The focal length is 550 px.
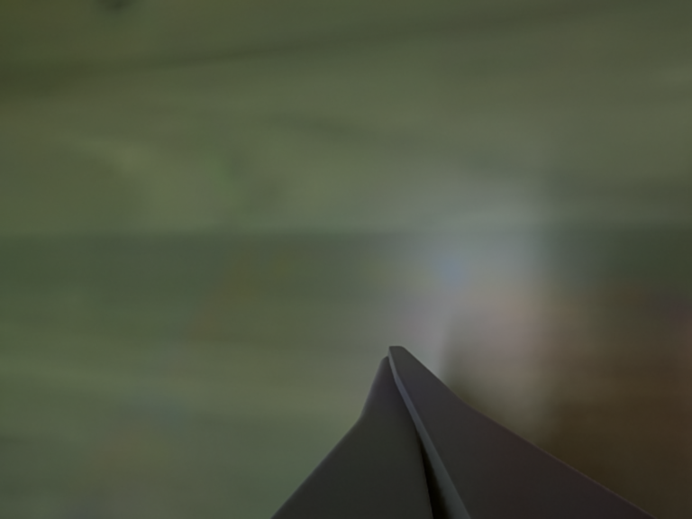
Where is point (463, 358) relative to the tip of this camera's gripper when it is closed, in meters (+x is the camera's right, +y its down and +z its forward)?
(0.026, 0.005, 0.053)

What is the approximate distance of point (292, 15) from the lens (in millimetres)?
208

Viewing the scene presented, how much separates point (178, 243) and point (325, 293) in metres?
0.061

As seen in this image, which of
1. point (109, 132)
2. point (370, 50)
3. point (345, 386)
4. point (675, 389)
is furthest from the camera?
point (109, 132)

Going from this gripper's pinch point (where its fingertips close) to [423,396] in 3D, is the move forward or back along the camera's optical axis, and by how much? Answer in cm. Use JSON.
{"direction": "back", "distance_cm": 3.5}

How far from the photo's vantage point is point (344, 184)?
7.41 inches

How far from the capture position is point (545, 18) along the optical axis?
17.8 centimetres

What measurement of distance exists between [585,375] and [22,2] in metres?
0.282

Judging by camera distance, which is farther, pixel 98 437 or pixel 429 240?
pixel 98 437

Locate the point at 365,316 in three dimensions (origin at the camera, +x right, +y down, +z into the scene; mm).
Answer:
(6, 18, 177)

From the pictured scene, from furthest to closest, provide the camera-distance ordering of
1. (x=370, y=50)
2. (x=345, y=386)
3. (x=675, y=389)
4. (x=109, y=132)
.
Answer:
(x=109, y=132) > (x=370, y=50) > (x=345, y=386) > (x=675, y=389)

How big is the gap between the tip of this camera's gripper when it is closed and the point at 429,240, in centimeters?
7.2

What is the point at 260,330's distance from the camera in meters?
0.187

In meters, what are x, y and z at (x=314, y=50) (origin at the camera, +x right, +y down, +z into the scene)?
(-0.011, -0.077, 0.202)

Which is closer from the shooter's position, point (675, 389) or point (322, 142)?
point (675, 389)

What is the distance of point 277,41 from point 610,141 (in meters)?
0.122

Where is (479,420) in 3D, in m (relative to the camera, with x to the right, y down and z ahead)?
(0.017, 0.020, 0.069)

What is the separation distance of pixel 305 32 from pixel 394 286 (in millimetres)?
101

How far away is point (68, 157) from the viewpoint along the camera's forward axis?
0.228 meters

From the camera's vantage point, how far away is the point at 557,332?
0.159m

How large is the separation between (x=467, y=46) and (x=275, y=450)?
14.7cm

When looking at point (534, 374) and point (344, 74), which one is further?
point (344, 74)

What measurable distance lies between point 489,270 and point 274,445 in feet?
0.289

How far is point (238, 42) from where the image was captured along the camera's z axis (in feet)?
0.699

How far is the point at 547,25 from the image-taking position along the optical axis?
177mm

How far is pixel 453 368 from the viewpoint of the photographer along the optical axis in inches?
6.53

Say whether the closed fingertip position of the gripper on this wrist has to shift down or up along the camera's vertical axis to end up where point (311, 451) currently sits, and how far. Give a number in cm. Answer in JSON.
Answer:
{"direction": "down", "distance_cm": 3.6}
